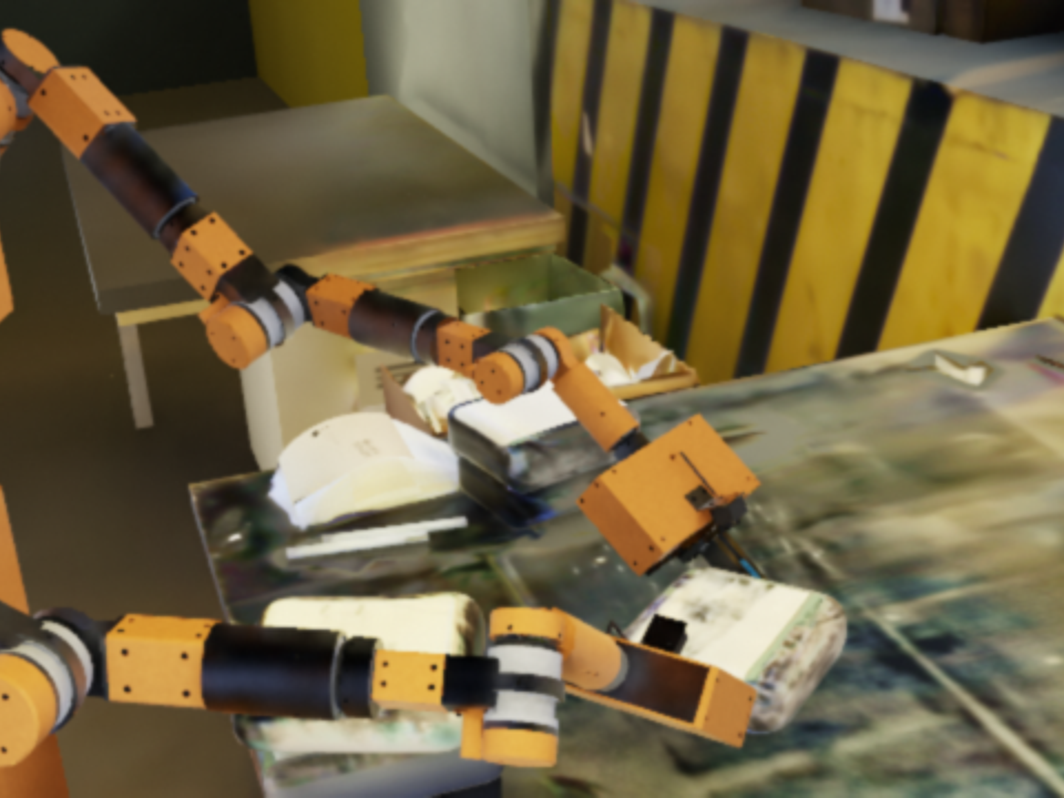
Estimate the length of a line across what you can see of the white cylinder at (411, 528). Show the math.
True size ≈ 15.6 cm
Endpoints: (321, 540), (467, 521)
Apparent size = √((467 − 321)² + (540 − 521)²) = 147 px
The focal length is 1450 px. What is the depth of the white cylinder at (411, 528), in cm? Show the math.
Distance from the camera = focal length × true size ÷ apparent size = 1450 × 15.6 ÷ 147 = 153.9 cm
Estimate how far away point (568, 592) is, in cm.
139.9
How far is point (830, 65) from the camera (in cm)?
233.6
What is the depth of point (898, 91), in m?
2.16
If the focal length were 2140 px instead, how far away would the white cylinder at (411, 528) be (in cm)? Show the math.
Distance from the camera = focal length × true size ÷ apparent size = 2140 × 15.6 ÷ 147 = 227.1 cm
